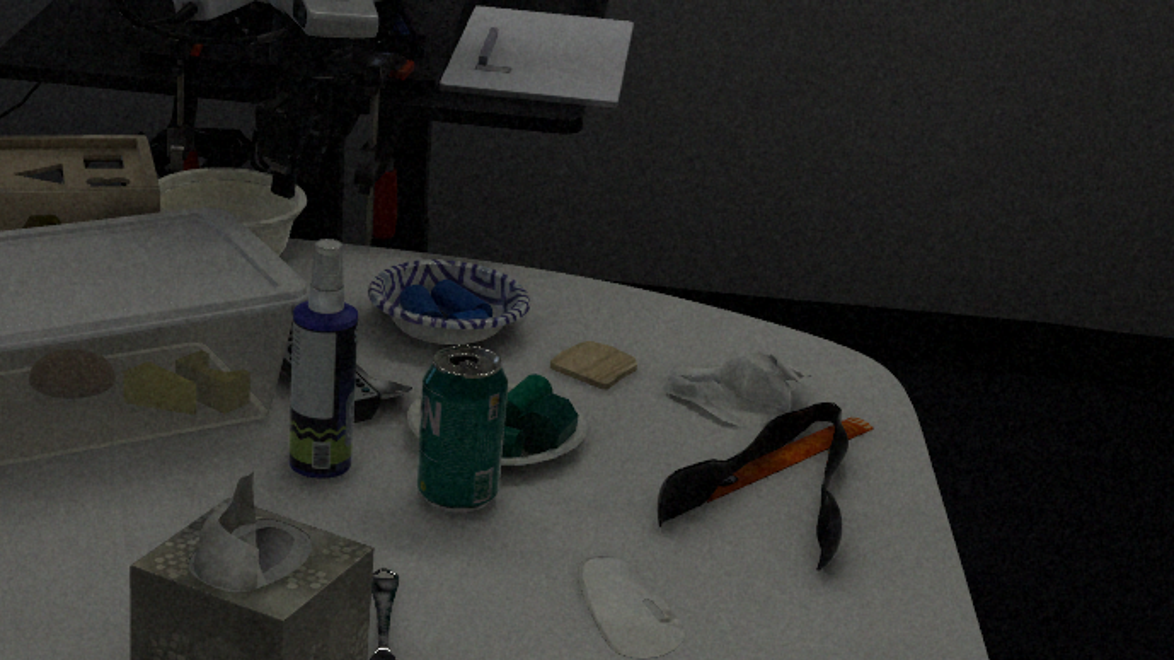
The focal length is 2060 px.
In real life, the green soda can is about 0.4 ft long.
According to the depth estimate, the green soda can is 5.2 ft from the camera.
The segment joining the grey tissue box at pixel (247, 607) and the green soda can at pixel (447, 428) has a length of 1.2 ft.
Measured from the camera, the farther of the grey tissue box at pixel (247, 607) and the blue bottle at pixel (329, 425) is the blue bottle.
